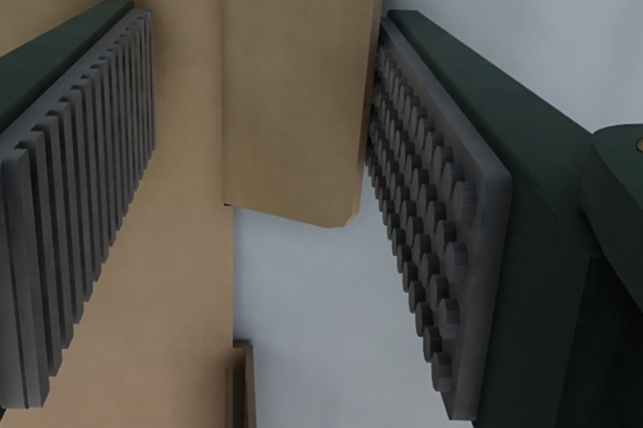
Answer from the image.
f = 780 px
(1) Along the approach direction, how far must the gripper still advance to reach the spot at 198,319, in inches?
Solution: around 1.0 inches
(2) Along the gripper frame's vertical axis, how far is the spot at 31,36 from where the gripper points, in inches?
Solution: up: 0.2 inches
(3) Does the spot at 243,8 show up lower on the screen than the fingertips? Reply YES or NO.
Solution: NO
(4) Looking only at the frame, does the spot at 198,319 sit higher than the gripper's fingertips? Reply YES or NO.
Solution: NO
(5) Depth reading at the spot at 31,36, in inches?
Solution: around 5.0 inches
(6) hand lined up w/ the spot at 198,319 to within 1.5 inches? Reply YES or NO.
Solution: NO
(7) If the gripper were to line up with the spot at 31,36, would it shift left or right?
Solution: left
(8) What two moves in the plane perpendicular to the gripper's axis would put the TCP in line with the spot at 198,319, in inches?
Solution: left: 0.5 inches, down: 2.2 inches
